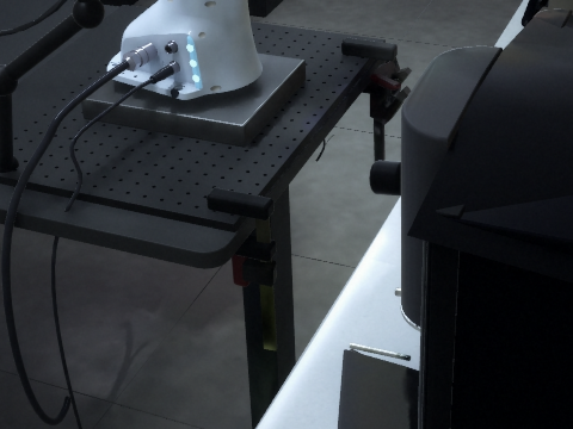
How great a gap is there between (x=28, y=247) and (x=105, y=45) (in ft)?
3.124

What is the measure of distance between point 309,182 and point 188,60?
1342 mm

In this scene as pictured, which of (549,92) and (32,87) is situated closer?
(549,92)

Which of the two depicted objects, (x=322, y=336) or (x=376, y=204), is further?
(x=376, y=204)

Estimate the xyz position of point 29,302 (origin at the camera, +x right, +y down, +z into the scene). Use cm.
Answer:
(-56.7, 19.3, 250.6)

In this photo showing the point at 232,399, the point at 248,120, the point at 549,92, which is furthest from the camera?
the point at 232,399

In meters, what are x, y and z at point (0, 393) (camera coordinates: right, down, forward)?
(-0.567, 0.356, 2.255)

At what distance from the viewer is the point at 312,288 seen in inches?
98.66

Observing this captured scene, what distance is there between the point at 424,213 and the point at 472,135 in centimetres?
7.1

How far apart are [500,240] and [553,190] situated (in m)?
0.050

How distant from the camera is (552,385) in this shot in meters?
0.616

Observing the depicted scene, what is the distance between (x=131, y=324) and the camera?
7.955ft

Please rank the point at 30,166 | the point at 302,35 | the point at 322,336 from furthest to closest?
the point at 302,35
the point at 30,166
the point at 322,336

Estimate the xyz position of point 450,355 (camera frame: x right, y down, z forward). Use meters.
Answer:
(0.090, 0.078, 0.630)

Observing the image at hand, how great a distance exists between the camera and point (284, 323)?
5.932 feet

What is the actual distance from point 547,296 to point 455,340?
0.062 metres

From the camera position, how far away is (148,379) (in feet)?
7.463

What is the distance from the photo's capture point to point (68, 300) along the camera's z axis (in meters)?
2.504

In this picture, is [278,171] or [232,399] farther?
[232,399]

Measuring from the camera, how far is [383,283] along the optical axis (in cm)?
108.6

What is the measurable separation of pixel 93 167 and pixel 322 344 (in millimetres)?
621

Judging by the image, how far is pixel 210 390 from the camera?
7.353 ft

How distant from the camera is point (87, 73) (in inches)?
69.95
